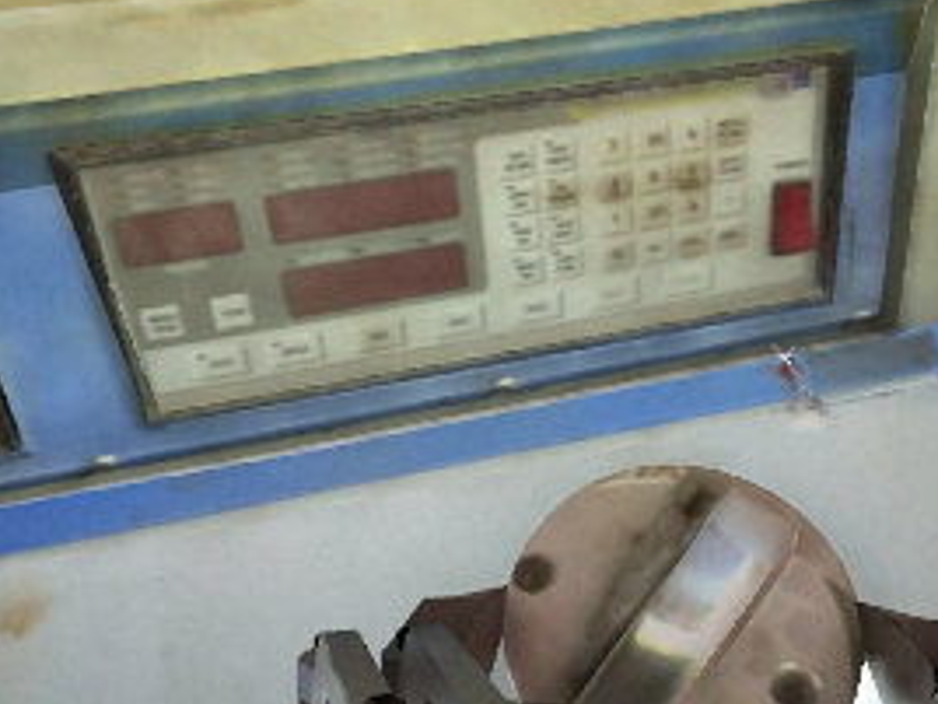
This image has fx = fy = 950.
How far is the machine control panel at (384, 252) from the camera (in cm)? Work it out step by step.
True span ≈ 26.0 cm
Edge pixels: (98, 288), (842, 195)
Span in pixels = √((842 - 98)² + (288 - 195)²) = 750 px
Distance = focal length · true span / span in pixels = 950 · 26.0 / 750 = 32.9 cm
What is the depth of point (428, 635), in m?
0.143
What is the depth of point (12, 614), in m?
0.255
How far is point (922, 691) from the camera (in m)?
0.161
